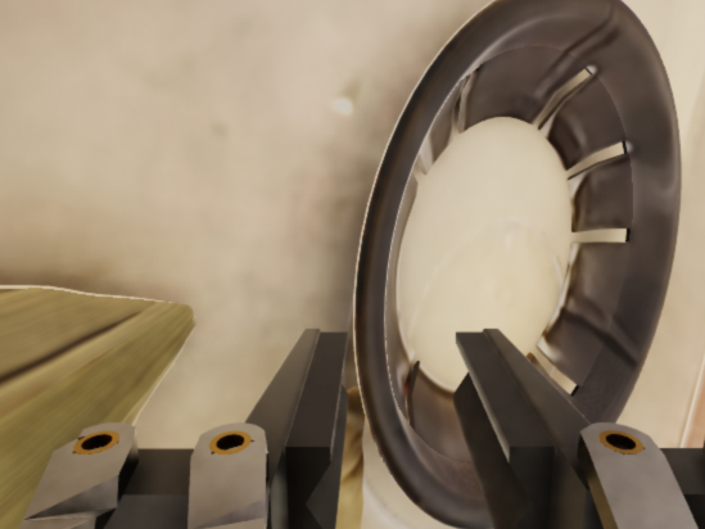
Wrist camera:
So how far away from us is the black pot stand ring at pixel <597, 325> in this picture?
12.2 in
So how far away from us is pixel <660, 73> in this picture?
9.8 in
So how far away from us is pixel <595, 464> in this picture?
2.6 in
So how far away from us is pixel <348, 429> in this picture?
7.0 in
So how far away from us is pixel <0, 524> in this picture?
4.3 in
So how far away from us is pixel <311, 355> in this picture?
4.6 in
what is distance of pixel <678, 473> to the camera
2.8 in
